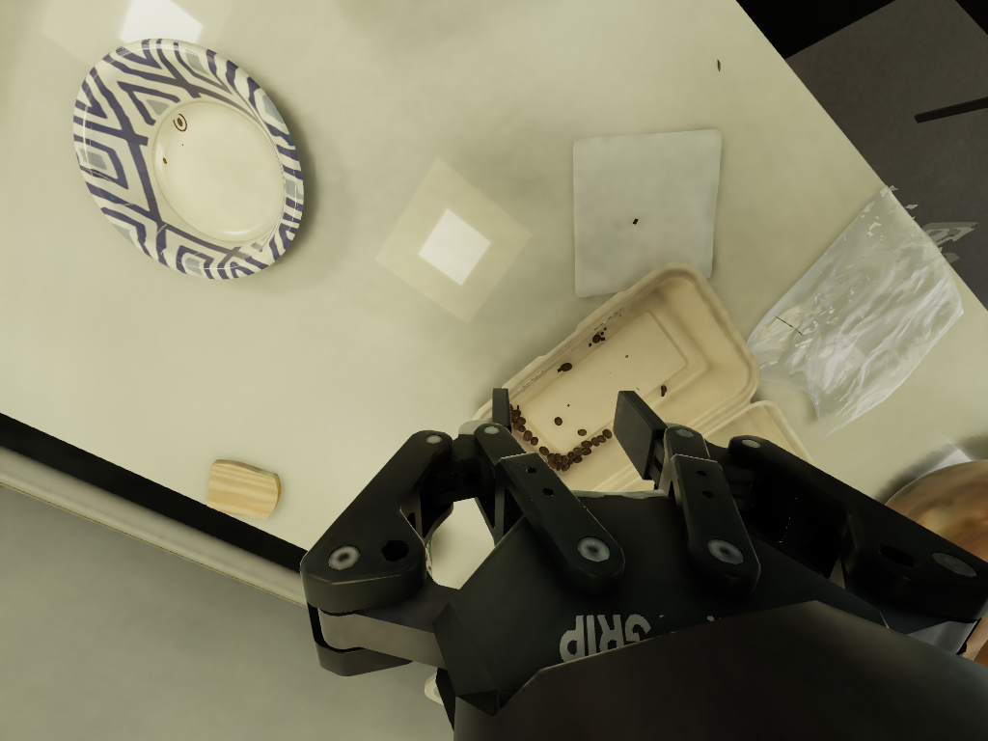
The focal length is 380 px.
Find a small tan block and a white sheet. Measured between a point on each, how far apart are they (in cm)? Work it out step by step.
Small tan block: pixel (239, 496), depth ≈ 40.0 cm
White sheet: pixel (623, 180), depth ≈ 31.6 cm
Offset across the image ≈ 48.1 cm
Depth offset = 40.0 - 31.6 = 8.4 cm
Straight-line distance = √(offset across the image² + depth offset²) = √(48.1² + 8.4²) = 48.8 cm
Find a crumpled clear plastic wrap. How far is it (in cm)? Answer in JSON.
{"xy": [875, 274], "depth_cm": 32.8}
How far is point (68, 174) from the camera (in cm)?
29.5
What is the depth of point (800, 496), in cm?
10.2
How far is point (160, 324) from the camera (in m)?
0.34
